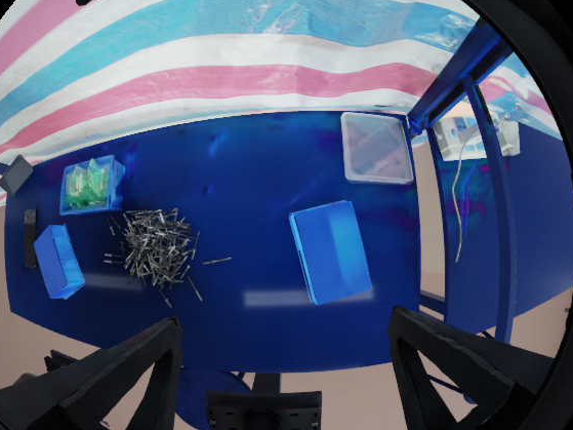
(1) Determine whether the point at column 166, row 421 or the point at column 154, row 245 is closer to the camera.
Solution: The point at column 166, row 421.
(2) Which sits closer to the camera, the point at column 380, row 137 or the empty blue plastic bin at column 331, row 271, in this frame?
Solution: The empty blue plastic bin at column 331, row 271.
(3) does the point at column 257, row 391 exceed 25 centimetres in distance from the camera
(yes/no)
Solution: Yes.
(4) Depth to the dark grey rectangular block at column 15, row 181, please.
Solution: 35.4 centimetres.
